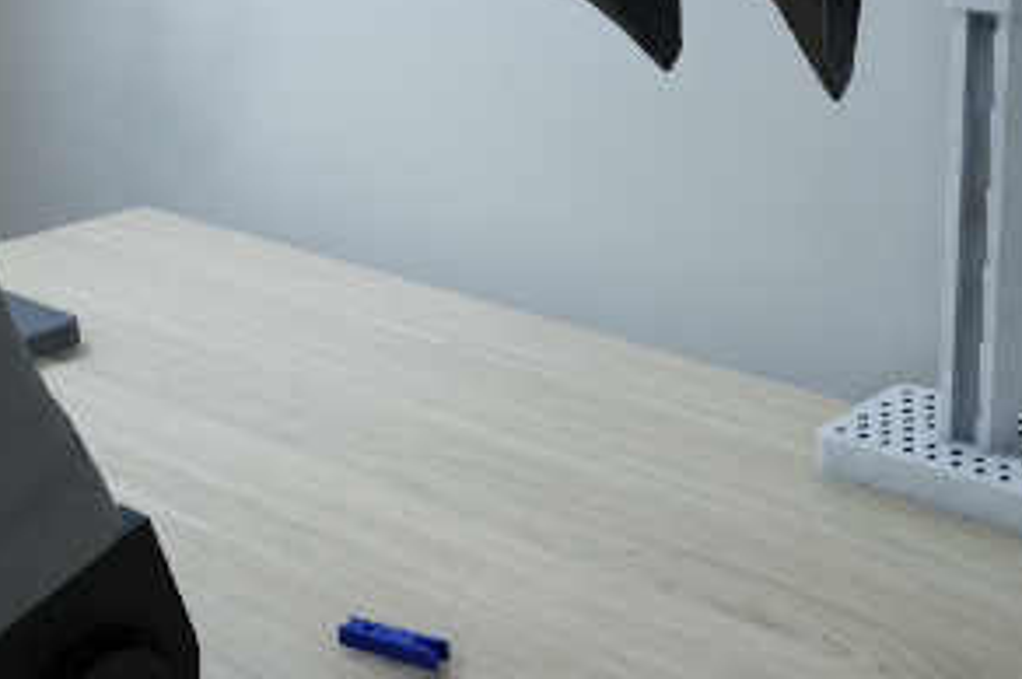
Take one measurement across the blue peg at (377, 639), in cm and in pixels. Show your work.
True size ~ 4.3 cm
Opposite edges: (339, 630), (447, 657)
Size in the image = sqrt((447 - 339)**2 + (657 - 630)**2) = 111 px
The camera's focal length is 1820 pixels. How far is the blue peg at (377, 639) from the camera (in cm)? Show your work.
Distance = focal length * true size / size in the image = 1820 * 4.3 / 111 = 70.5 cm
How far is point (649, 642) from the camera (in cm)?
69.7
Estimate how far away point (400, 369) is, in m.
0.979
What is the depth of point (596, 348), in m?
1.007
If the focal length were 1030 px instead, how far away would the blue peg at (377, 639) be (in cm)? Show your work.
Distance = focal length * true size / size in the image = 1030 * 4.3 / 111 = 39.9 cm
